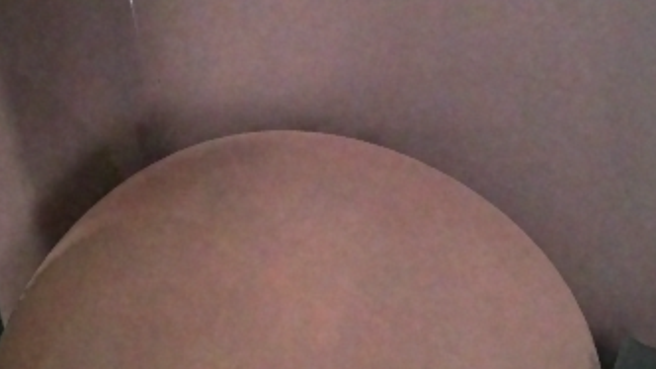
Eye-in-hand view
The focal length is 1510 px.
Between the point at column 560, row 267 and the point at column 449, row 247, the one that comes first in depth is the point at column 449, row 247.
Between the point at column 645, row 239 and the point at column 198, row 316, the one that comes first in depth is the point at column 198, row 316.
Between the point at column 265, row 358 and the point at column 111, row 66, the one that comes first in depth is the point at column 265, row 358.
The range from the camera to the point at column 629, row 342 is 0.10m.
The estimated distance from the point at column 645, row 239 to the point at column 265, row 358 is 0.04m.
Straight-line distance, the point at column 111, row 66 to the point at column 198, row 316: 0.03m.
